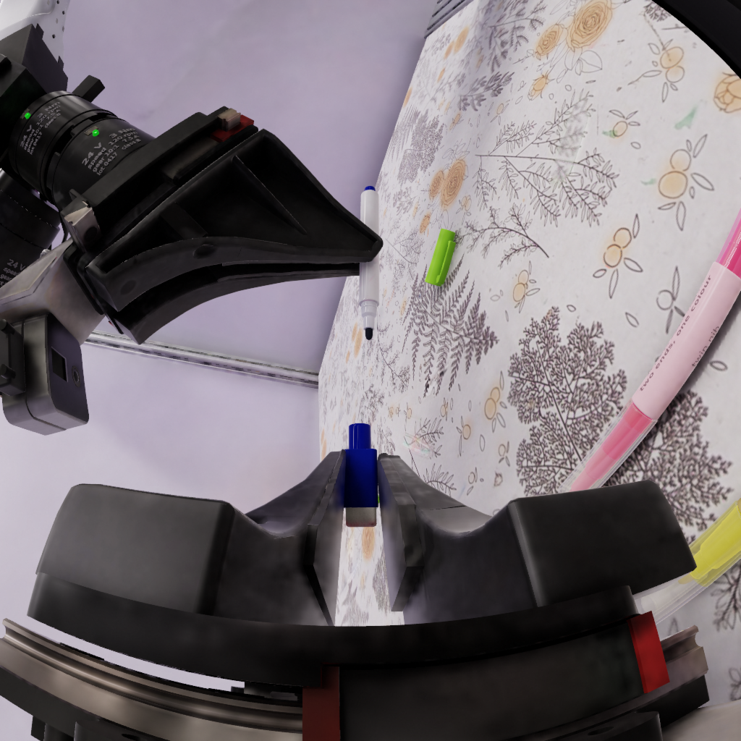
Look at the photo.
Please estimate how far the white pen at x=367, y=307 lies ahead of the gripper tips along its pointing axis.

Roughly 5.6 cm.

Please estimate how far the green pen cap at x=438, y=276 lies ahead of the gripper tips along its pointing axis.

Roughly 15.6 cm.

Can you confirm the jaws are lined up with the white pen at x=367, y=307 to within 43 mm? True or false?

true

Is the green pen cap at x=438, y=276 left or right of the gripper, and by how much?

5.6 cm to the right, more or less.

